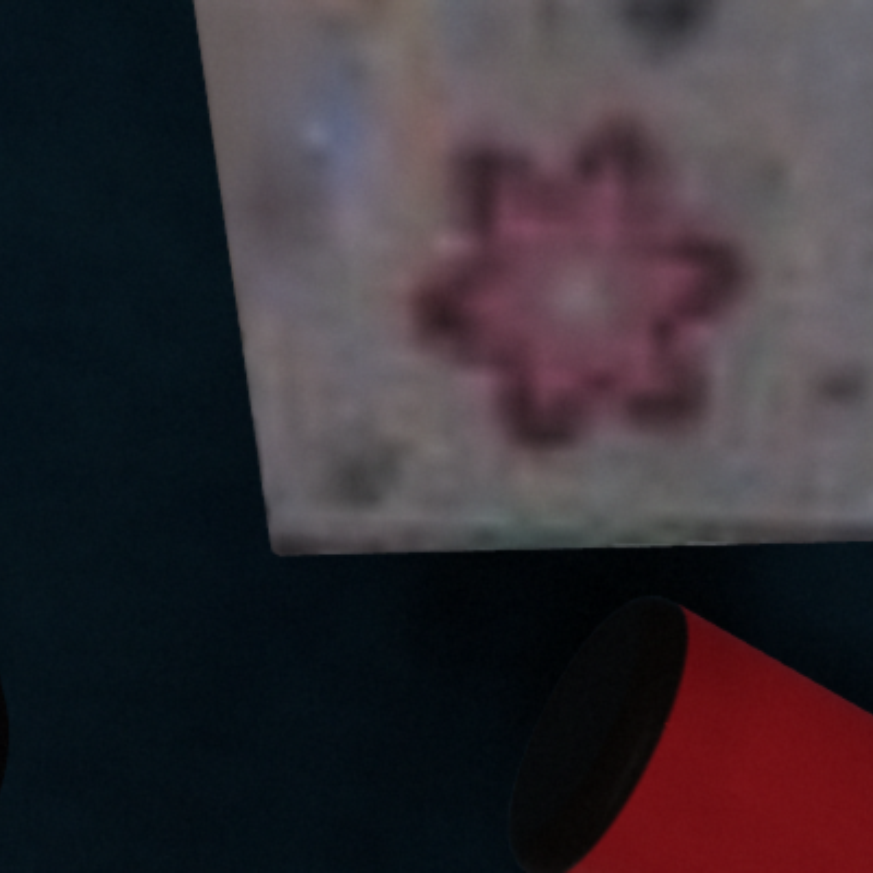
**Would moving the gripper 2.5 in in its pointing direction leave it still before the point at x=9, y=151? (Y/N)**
Y

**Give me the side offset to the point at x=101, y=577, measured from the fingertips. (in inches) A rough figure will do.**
4 in left or so.

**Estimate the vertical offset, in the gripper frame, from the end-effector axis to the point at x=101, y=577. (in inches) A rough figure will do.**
Move the gripper 3 in down.

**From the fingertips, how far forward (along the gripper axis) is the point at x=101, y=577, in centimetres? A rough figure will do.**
Approx. 12 cm.

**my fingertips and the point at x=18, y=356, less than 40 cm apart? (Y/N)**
Y

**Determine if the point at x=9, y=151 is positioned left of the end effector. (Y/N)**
Y

